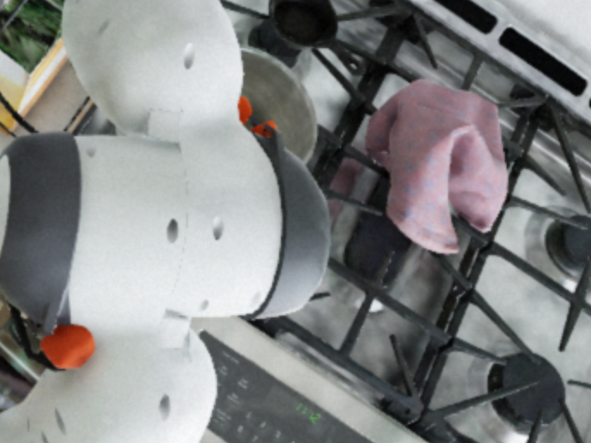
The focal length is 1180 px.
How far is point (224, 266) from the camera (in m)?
0.700
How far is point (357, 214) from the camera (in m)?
1.471
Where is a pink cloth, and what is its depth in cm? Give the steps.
Pixel: (464, 152)
Edges: (423, 79), (451, 253)
Apparent size = sqrt((451 - 423)**2 + (253 - 79)**2) = 176 px
Real size ~ 22.7 cm
Distance = focal length * real size / apparent size = 1180 * 22.7 / 176 = 152.2 cm
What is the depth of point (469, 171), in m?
1.429
